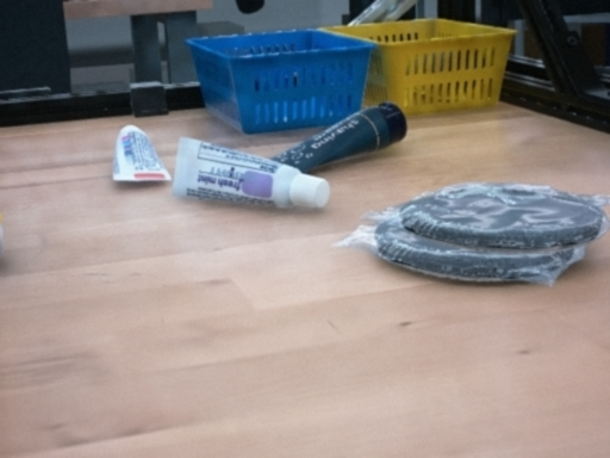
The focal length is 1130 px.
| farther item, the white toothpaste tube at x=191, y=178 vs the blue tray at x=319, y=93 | the blue tray |
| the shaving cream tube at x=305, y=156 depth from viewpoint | 27.4 inches |
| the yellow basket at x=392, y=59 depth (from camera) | 32.7 inches |
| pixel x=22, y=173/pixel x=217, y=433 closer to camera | pixel x=217, y=433 |
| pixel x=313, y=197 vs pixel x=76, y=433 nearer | pixel x=76, y=433 |
